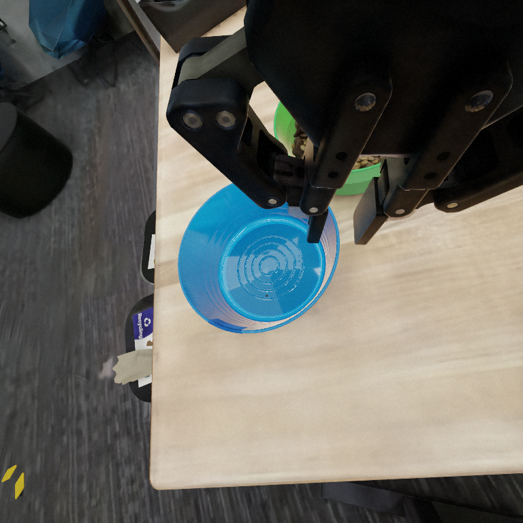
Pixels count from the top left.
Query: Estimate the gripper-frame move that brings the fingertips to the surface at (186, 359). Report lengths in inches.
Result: left: 4.5 in, down: 2.9 in, forward: 3.5 in
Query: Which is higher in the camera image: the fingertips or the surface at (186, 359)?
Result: the fingertips
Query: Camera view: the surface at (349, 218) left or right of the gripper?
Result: right
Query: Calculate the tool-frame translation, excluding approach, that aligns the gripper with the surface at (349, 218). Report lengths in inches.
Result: right: 1.0 in, up: 1.5 in
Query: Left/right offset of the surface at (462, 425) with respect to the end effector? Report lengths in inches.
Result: right: 2.9 in
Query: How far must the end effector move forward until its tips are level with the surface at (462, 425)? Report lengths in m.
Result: 0.042 m
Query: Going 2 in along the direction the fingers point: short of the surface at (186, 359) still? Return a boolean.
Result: true
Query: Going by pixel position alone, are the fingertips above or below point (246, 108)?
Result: below
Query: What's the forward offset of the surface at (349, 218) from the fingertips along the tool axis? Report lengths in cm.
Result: 5.6 cm
